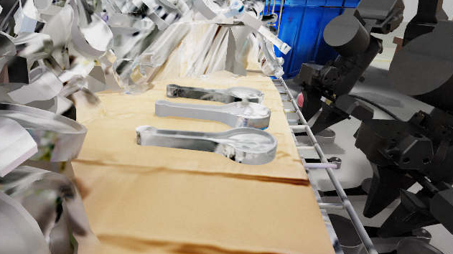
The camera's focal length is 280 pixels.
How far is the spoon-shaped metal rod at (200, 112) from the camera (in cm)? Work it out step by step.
Actual size ≈ 14.0 cm
Edge pixels: (155, 110), (270, 116)
Size in pixels = √((270 − 155)² + (116 − 110)²) = 115 px
Distance = focal length × actual size / size in pixels = 280 × 14.0 / 115 = 34.1 cm
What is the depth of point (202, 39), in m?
0.53
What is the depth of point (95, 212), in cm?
19.5
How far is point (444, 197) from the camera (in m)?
0.25
